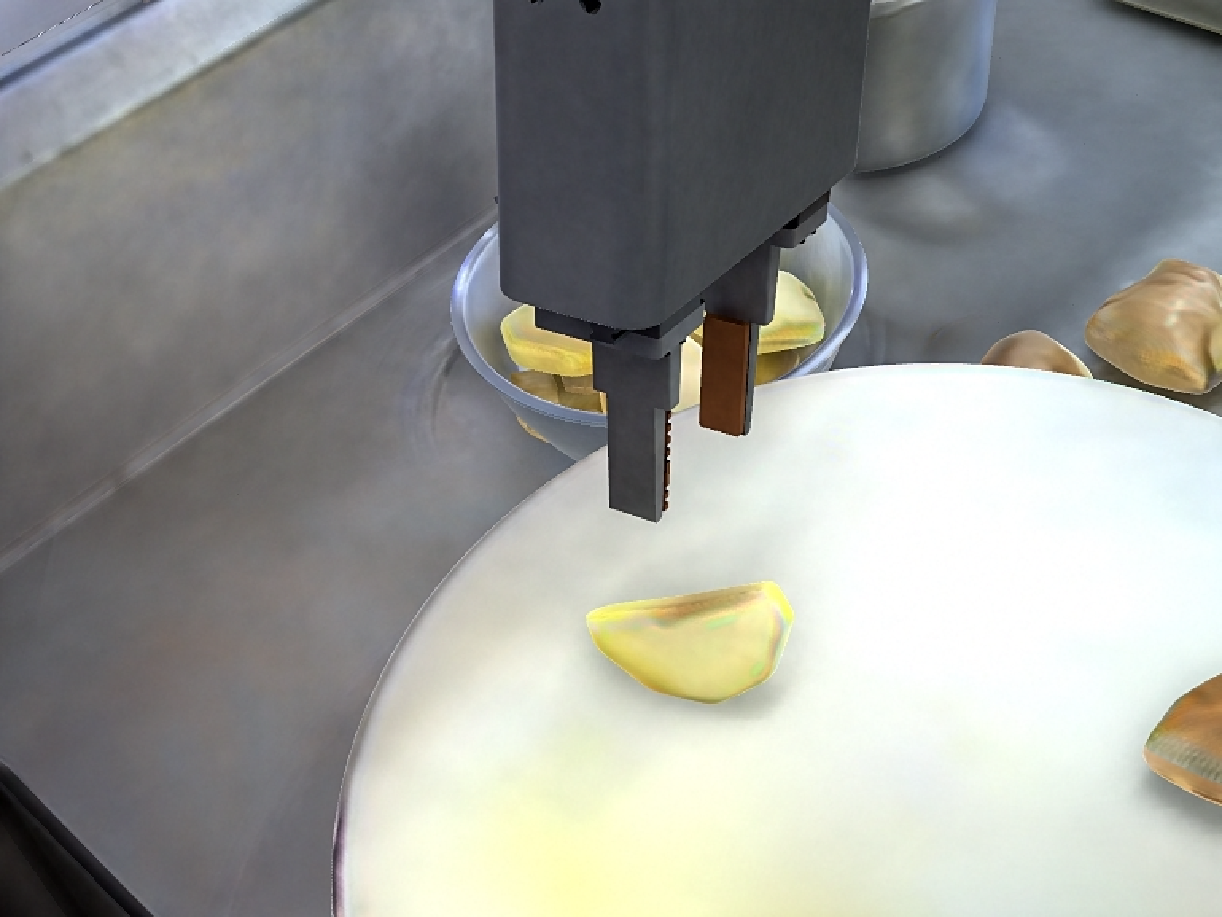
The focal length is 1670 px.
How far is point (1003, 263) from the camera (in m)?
0.798
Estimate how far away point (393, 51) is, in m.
0.778
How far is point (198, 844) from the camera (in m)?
0.624
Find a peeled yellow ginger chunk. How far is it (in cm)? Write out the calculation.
Position in the image: (719, 645)
Edges: (686, 595), (703, 703)
Span in the image = sqrt((703 - 686)**2 + (703 - 595)**2) = 109 px
Real span ~ 3.6 cm
Distance from the camera = focal length * real span / span in the image = 1670 * 3.6 / 109 = 55.2 cm
